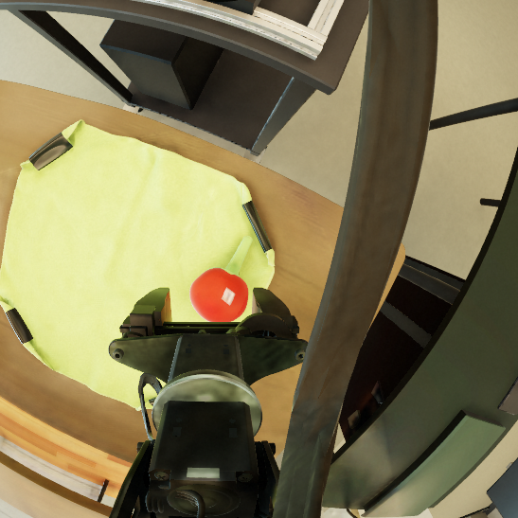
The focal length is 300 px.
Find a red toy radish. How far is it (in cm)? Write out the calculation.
Position in the image: (219, 298)
Endpoints: (217, 267), (247, 302)
Apparent span = √((247 − 217)² + (302 − 267)²) = 46 px
True span ≈ 4.1 cm
Depth = focal length × true span / apparent span = 300 × 4.1 / 46 = 26.7 cm
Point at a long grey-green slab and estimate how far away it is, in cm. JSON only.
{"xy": [430, 472], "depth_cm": 46.0}
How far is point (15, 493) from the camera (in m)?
0.243
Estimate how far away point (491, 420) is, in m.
0.451
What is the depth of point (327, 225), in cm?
28.0
